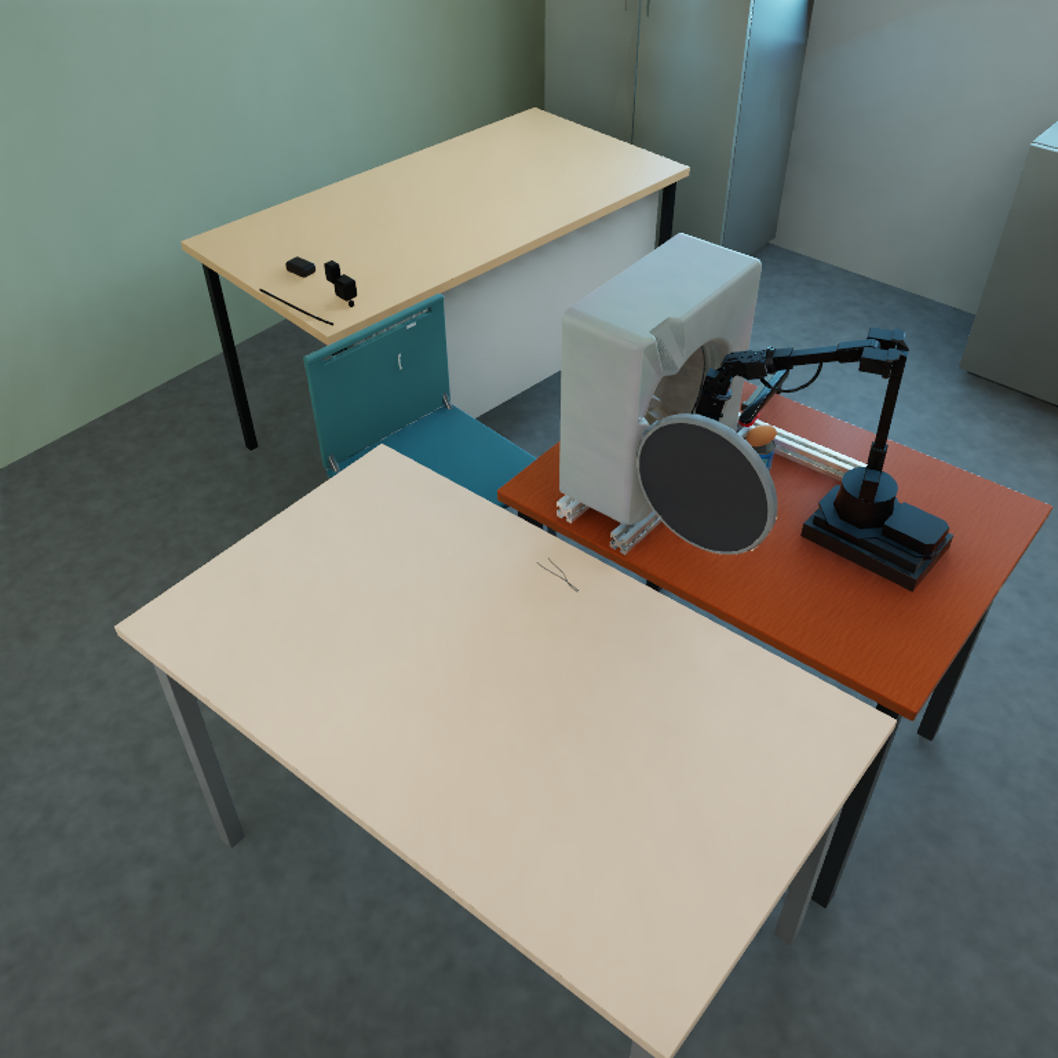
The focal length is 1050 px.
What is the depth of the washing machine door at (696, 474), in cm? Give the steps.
Actual size ≈ 27.6 cm
Edge pixels: (649, 427), (763, 540)
Size in pixels = √((763 - 649)² + (540 - 427)²) = 161 px
Depth = focal length · actual size / size in pixels = 1050 · 27.6 / 161 = 180.0 cm
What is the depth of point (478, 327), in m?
3.062
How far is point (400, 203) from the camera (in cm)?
313.3
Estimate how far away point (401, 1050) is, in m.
2.061
